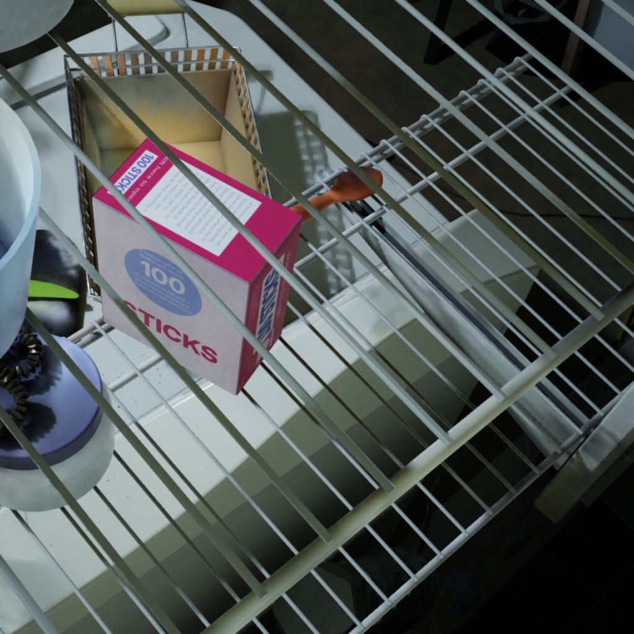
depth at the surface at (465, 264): 1052 millimetres
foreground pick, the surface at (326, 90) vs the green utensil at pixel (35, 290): The green utensil at pixel (35, 290)
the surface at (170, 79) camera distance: 1200 millimetres
